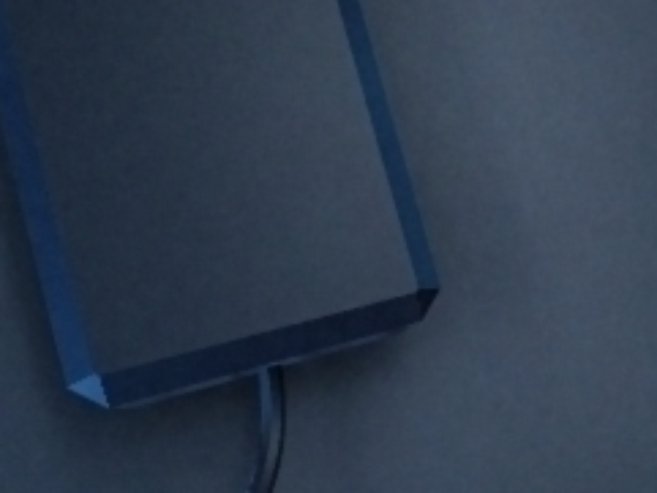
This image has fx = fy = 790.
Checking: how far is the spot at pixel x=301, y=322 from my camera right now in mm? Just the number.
137
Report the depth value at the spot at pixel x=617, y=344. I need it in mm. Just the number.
174
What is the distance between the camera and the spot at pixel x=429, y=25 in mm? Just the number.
186
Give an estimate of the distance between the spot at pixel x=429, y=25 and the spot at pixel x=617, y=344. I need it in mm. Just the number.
87
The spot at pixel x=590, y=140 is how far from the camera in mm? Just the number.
183
